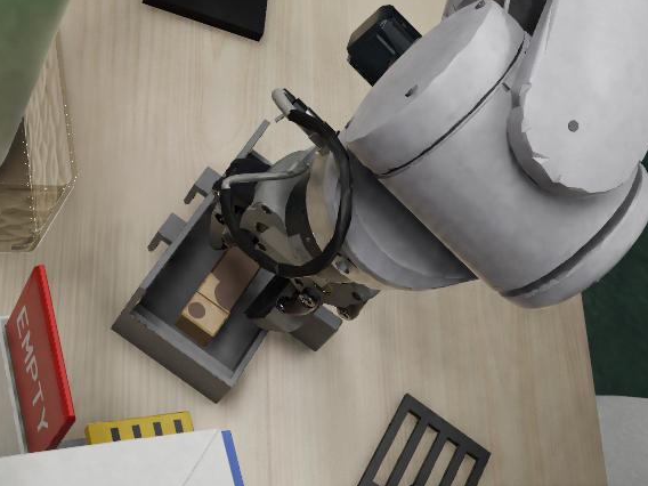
Prompt: In terms of distance to the camera, which is greater: the sign at x=32, y=317 or the spotted rectangular block at x=201, y=322?
Response: spotted rectangular block

Prompt: How far away from the viewer does the spot at x=132, y=181 sit? [metres]
Response: 0.736

Prompt: Work out how far the sign at x=32, y=317 is from the spotted rectangular block at x=201, y=322. [metres]
Response: 0.228

Prompt: depth from camera for the spot at x=81, y=205
[metres]
Response: 0.714

Prompt: Give me the depth of the spot at x=351, y=458. [metres]
Response: 0.711

Prompt: From the camera, how far is the spot at x=620, y=428? [metres]
Response: 1.191

